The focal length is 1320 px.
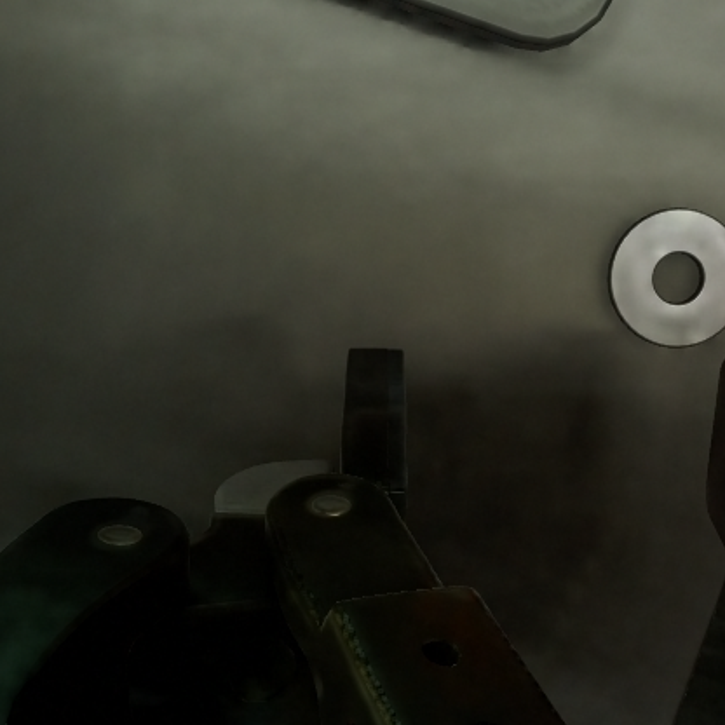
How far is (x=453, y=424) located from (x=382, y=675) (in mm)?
104

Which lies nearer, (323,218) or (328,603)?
(328,603)

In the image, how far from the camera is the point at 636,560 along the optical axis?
0.195 meters

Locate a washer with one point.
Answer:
(703, 326)

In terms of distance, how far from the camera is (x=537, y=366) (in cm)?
19.1

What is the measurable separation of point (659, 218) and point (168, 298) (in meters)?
0.071

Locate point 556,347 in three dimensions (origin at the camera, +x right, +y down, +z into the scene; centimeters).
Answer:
(2.8, -0.2, 19.1)

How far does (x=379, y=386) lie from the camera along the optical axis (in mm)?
150

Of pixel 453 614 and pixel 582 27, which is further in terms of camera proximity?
pixel 582 27

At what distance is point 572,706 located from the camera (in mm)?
197

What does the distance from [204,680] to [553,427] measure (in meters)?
0.088

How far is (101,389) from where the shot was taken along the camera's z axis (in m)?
0.190

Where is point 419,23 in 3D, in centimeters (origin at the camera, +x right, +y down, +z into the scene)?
(0.8, -4.8, 18.5)

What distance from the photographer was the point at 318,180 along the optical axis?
0.615 ft

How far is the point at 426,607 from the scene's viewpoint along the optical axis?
96 millimetres

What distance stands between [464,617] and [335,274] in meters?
0.099

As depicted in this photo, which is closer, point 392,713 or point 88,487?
point 392,713

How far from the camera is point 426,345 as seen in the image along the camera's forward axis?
0.191m
